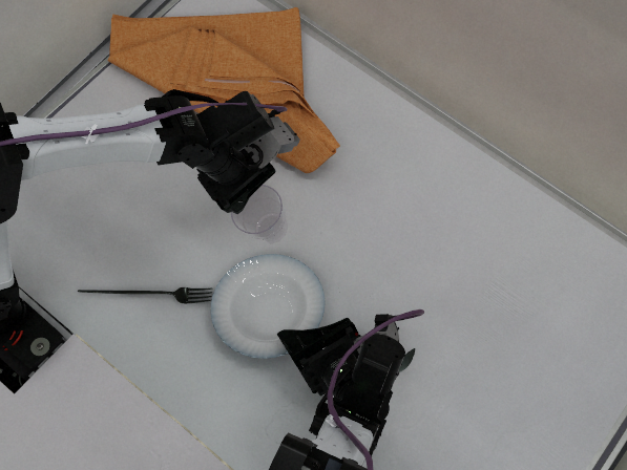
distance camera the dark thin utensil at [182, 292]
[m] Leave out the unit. 1.32
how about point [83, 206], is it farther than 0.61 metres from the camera Yes
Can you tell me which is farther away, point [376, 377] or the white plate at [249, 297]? white plate at [249, 297]
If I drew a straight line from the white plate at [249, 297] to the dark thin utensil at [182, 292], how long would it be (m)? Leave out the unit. 0.11
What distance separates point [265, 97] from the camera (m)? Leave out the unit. 1.43
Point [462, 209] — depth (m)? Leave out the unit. 1.37
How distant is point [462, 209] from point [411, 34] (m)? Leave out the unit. 0.31
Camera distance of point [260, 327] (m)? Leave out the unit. 1.28
